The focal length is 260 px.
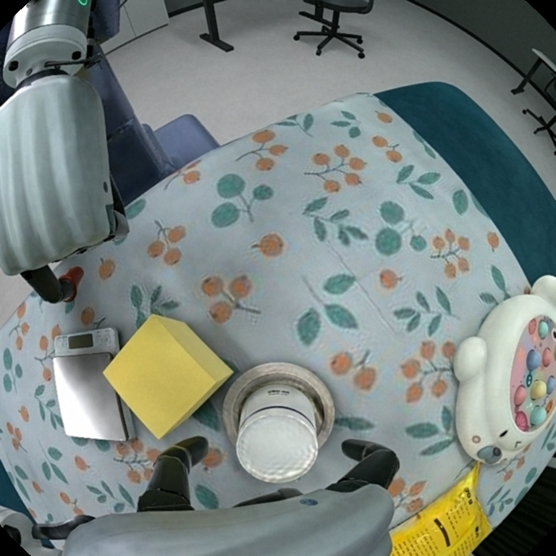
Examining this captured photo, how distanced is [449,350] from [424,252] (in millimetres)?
115

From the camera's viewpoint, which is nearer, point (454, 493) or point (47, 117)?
point (47, 117)

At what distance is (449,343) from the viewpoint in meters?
0.233

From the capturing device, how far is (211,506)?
0.189 m

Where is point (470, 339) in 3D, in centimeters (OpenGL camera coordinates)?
(21.1, -6.8, -21.9)

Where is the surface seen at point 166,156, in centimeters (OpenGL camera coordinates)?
(-24.3, 26.5, -47.8)

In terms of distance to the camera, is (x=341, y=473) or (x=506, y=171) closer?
(x=341, y=473)

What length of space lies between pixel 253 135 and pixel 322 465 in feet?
1.290

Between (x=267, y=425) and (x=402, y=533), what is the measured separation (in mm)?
238

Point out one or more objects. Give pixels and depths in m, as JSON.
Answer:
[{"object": "white paper cup", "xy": [280, 455], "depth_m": 0.141}, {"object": "round coaster", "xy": [255, 374], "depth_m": 0.219}, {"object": "yellow block", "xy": [153, 389], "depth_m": 0.160}]

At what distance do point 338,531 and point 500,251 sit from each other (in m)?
0.380

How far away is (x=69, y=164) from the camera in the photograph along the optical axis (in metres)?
0.082

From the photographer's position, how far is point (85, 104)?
0.080 meters

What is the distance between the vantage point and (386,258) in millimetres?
257

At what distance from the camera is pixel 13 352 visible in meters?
0.225

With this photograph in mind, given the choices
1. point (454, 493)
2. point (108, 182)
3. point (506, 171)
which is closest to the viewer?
point (108, 182)

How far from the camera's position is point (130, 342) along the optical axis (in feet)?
0.554

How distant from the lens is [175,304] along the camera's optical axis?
24.6 cm
